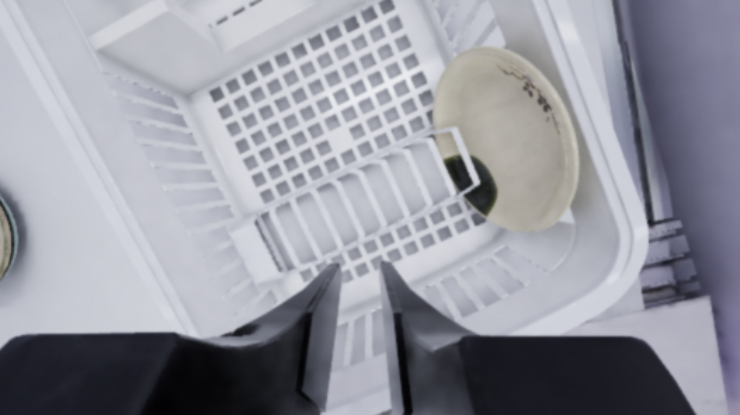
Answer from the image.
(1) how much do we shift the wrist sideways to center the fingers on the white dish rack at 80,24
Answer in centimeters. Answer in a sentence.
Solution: The side offset from the fingertips to the white dish rack at 80,24 works out to 21.5 centimeters to the left.
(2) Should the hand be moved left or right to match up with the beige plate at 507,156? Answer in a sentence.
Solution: Relative to my fingers, the beige plate at 507,156 is on my right.
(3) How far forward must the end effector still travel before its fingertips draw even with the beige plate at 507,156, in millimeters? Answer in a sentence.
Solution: Depth-wise, along the approach, the beige plate at 507,156 lies in front of the fingers by 123 millimeters.
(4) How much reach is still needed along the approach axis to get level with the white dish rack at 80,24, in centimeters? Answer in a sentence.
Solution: For the fingertips to be even with the white dish rack at 80,24, the arm must advance 18.0 centimeters.
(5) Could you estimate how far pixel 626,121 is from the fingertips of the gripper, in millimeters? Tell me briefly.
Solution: Straight-line range from the fingertips to pixel 626,121: 373 millimeters.
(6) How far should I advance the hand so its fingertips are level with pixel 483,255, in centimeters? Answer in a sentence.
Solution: In the pointing direction, the distance still to close between the jaws and pixel 483,255 is 9.7 centimeters.
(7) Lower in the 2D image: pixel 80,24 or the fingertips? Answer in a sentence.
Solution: The fingertips are lower in the 2D image.
